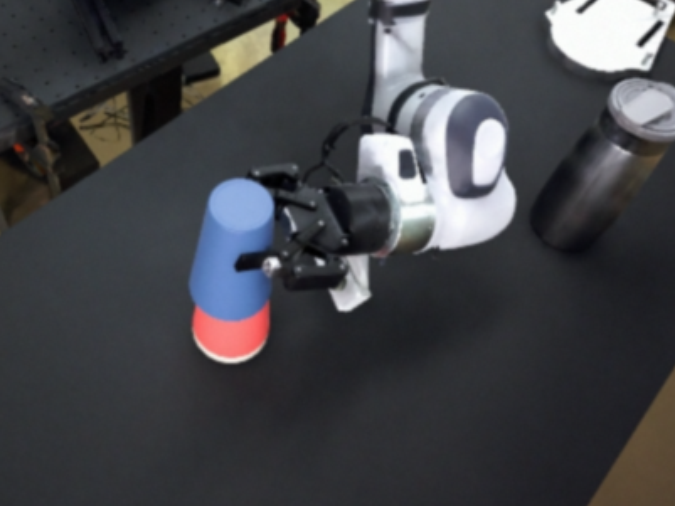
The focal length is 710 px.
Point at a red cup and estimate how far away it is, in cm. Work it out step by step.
Pixel: (224, 343)
Edge pixels: (193, 332), (269, 327)
Size in the image = sqrt((269 - 193)**2 + (332 - 327)**2) = 76 px
Real size ~ 8.5 cm
Depth = focal length * real size / size in the image = 710 * 8.5 / 76 = 79.4 cm
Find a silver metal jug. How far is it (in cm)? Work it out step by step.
Pixel: (603, 148)
Edge pixels: (564, 159), (626, 206)
Size in the image = sqrt((626 - 564)**2 + (206 - 159)**2) = 78 px
Real size ~ 9.0 cm
Depth = focal length * real size / size in the image = 710 * 9.0 / 78 = 81.9 cm
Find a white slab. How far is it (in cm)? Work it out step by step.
Pixel: (606, 56)
Edge pixels: (553, 2), (656, 53)
Size in the image = sqrt((656 - 553)**2 + (53 - 2)**2) = 115 px
Real size ~ 18.3 cm
Depth = focal length * real size / size in the image = 710 * 18.3 / 115 = 113.0 cm
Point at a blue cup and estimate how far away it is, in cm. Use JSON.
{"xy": [236, 293], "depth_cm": 69.1}
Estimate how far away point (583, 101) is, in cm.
109.9
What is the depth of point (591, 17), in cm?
119.2
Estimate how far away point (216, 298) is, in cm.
70.3
